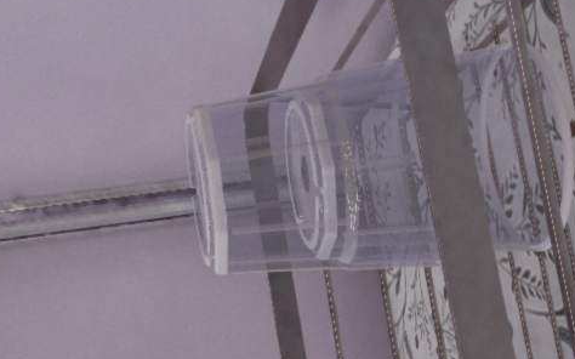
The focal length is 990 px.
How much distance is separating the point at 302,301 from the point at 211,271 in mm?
79

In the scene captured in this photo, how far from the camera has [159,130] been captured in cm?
72.4

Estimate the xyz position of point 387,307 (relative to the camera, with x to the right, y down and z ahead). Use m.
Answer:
(0.054, 0.069, 0.536)

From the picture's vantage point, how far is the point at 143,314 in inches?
31.26

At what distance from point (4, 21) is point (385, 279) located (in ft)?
0.851

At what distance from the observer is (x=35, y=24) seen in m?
0.572

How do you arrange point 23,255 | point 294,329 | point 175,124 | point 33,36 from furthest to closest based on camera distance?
point 23,255
point 175,124
point 33,36
point 294,329

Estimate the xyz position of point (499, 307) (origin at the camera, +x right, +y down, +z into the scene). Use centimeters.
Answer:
(5.2, 3.1, 24.3)

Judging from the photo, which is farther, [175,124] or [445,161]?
[175,124]

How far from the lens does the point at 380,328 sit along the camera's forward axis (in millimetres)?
812

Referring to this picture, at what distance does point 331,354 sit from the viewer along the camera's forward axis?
2.622ft

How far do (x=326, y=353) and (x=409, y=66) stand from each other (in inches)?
22.52

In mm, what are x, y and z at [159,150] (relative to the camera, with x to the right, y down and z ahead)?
(-98, -22, 755)

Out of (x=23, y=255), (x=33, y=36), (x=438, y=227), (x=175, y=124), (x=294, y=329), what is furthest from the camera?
(x=23, y=255)

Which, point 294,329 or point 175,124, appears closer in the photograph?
point 294,329

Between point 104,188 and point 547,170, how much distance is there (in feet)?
1.919

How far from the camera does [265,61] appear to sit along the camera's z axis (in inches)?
18.27

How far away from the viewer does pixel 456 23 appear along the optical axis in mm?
530

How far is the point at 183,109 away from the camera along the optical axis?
2.303 ft

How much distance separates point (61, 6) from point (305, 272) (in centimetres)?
34.6

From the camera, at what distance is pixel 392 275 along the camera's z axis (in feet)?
2.360

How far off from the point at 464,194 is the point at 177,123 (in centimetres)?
48.9

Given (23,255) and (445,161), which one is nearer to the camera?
(445,161)
